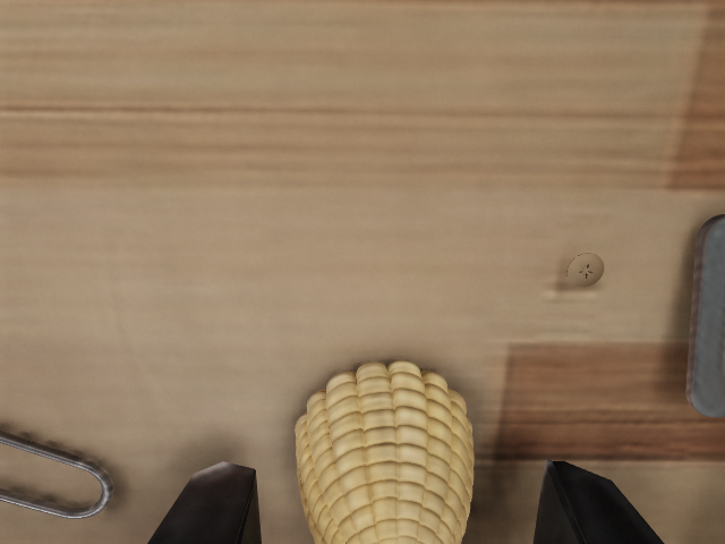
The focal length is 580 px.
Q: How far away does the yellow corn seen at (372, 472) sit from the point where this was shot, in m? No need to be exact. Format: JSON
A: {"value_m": 0.10}
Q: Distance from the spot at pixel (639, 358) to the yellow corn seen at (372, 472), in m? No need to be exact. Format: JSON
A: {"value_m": 0.06}
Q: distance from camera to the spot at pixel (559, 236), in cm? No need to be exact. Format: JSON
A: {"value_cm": 11}
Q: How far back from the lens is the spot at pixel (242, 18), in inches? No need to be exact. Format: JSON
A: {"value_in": 4}
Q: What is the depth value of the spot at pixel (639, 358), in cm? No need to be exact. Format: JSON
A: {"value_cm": 12}
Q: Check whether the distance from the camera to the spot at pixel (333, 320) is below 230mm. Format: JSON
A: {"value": true}
